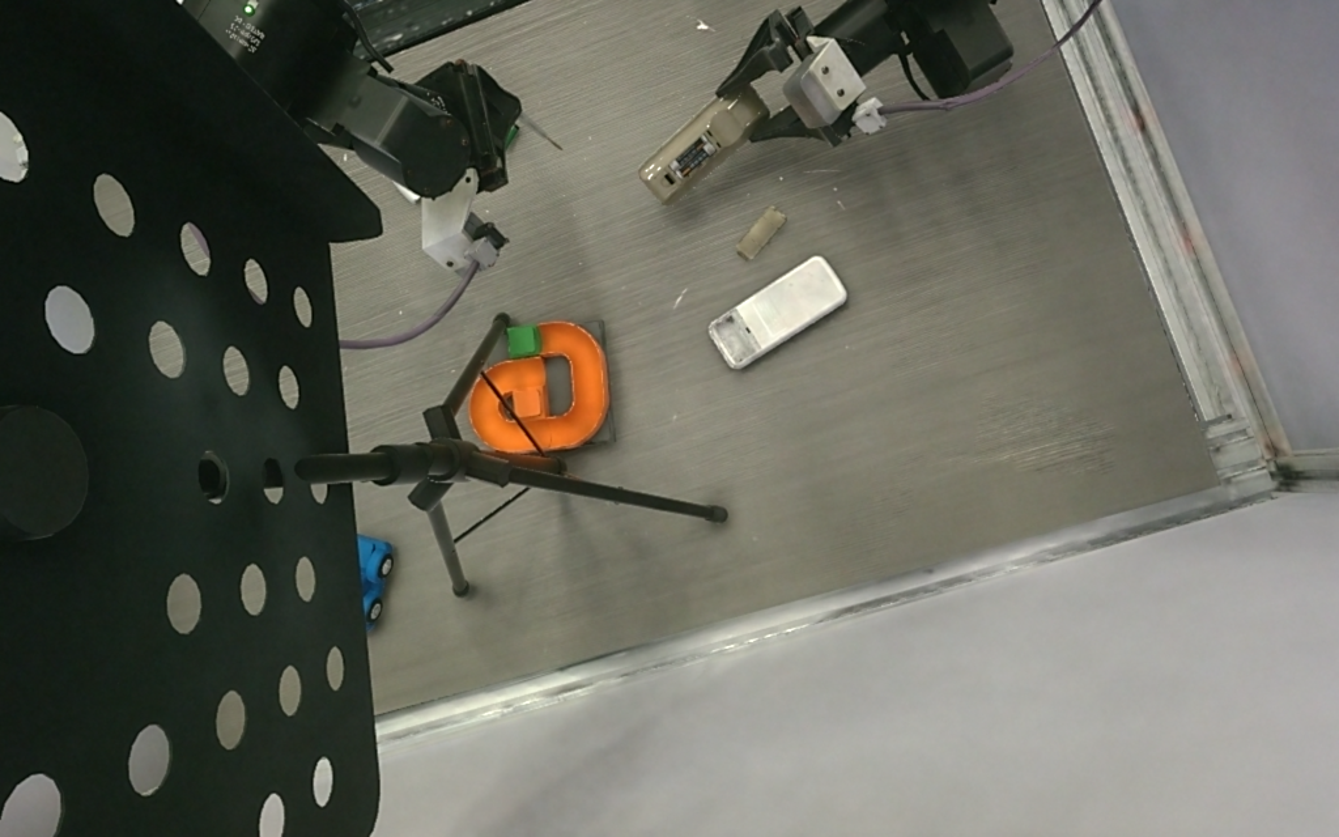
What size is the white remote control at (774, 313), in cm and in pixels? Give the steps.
Physical span ≈ 13.5 cm
Edges: (718, 350), (835, 275)
Span in pixels = √((835 - 718)² + (350 - 275)²) = 139 px
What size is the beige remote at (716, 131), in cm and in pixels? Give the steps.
Physical span ≈ 13.3 cm
Edges: (650, 190), (759, 94)
Span in pixels = √((759 - 650)² + (190 - 94)²) = 145 px
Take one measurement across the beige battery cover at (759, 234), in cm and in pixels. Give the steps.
Physical span ≈ 6.1 cm
Edges: (740, 257), (779, 212)
Span in pixels = √((779 - 740)² + (257 - 212)²) = 60 px
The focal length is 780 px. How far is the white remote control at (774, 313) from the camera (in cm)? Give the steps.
Depth = focal length × physical span / span in pixels = 780 × 13.5 / 139 = 75.8 cm
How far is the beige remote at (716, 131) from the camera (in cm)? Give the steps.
Depth = focal length × physical span / span in pixels = 780 × 13.3 / 145 = 71.5 cm
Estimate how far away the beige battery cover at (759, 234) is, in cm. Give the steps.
Depth = focal length × physical span / span in pixels = 780 × 6.1 / 60 = 79.3 cm
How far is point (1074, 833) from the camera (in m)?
0.271
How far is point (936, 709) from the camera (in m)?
0.439
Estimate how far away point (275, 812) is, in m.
0.708
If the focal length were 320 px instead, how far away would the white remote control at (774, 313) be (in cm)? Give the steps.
Depth = focal length × physical span / span in pixels = 320 × 13.5 / 139 = 31.1 cm
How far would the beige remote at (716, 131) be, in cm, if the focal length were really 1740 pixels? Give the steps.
Depth = focal length × physical span / span in pixels = 1740 × 13.3 / 145 = 159.6 cm
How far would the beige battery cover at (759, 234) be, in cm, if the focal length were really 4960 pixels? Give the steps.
Depth = focal length × physical span / span in pixels = 4960 × 6.1 / 60 = 504.3 cm
